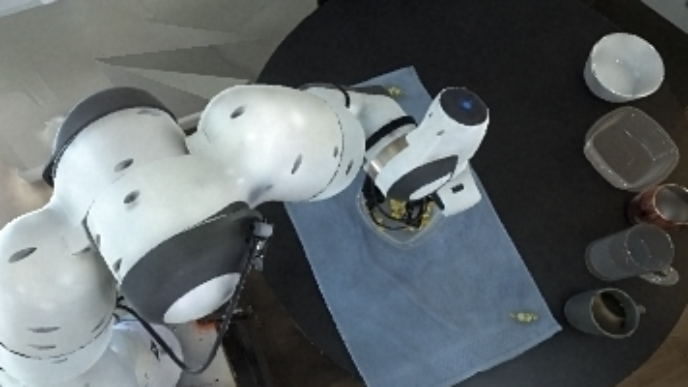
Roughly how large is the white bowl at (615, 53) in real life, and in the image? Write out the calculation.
Physical size ≈ 16.3 cm
Edges: (589, 52), (658, 87)
Size in pixels = √((658 − 589)² + (87 − 52)²) = 77 px
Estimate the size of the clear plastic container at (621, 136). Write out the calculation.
Physical size ≈ 17.8 cm
Edges: (599, 119), (661, 181)
Size in pixels = √((661 − 599)² + (181 − 119)²) = 88 px
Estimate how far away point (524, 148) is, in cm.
116.0
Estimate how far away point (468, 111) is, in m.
0.682
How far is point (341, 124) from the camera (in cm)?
48.9
